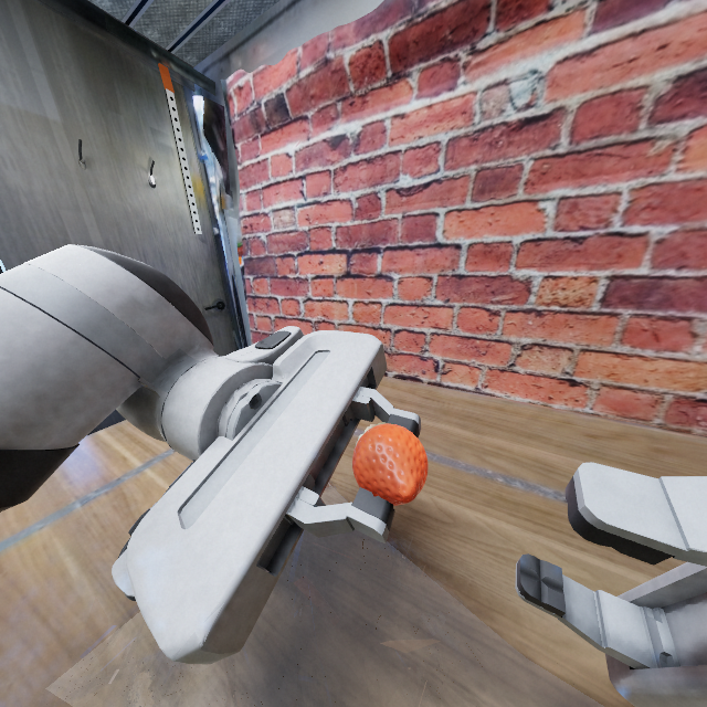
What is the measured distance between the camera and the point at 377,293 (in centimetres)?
68.0

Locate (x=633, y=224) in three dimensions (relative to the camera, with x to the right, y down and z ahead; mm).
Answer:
(472, -217, 410)

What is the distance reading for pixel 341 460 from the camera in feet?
1.36

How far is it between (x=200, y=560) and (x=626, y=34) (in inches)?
31.43

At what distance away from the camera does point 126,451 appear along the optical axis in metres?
0.46

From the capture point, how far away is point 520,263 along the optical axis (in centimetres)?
50.0

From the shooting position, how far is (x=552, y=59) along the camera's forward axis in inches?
16.39

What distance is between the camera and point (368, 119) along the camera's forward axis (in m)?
0.59

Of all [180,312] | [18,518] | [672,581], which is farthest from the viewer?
[18,518]

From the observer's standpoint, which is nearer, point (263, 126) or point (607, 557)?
point (607, 557)

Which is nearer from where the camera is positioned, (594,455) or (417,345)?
(594,455)

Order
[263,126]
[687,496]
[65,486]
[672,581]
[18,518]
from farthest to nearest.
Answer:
[263,126] → [65,486] → [18,518] → [672,581] → [687,496]

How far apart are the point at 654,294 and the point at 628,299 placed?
0.104ft

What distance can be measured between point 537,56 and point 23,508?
1.10 metres

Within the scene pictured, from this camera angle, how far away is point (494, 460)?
15.72 inches

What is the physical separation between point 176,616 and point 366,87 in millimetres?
875

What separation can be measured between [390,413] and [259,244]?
2.943ft

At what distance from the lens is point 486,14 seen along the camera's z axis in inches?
17.09

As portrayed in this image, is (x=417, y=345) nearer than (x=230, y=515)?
No

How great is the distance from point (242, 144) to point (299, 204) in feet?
1.05

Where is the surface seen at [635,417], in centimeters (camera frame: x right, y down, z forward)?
(55.5, 12.5, 47.8)

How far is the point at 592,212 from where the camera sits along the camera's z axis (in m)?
0.43

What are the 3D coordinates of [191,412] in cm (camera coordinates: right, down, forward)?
(-10.6, 3.9, 15.9)
